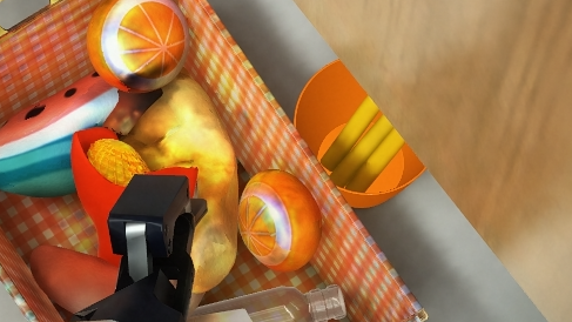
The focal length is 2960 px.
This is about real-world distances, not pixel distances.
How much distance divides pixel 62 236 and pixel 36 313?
4.20 inches

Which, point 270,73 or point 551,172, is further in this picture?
point 270,73

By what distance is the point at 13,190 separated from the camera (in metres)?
1.616

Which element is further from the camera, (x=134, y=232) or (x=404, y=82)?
(x=134, y=232)

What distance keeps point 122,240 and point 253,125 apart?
0.851 ft

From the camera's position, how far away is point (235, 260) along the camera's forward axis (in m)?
1.646

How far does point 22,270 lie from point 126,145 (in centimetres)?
9.3

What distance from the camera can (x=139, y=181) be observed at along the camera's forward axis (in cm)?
140.1

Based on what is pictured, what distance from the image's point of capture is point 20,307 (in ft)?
5.042

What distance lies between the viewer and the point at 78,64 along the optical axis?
164.8cm

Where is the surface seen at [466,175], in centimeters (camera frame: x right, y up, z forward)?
(6.8, -0.5, 110.5)

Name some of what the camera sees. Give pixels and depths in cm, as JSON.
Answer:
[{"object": "toy chip", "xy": [370, 107], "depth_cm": 163.5}, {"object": "toy watermelon slice", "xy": [39, 165], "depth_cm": 160.1}, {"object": "toy orange", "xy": [278, 232], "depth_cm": 157.2}]

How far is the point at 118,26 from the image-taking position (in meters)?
1.587

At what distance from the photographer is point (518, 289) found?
165.0 cm

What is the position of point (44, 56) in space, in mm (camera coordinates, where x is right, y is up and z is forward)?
(-133, 57, 1619)

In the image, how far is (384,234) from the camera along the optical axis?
5.435ft

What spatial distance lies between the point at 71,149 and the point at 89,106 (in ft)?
0.087

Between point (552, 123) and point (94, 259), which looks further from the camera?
point (94, 259)
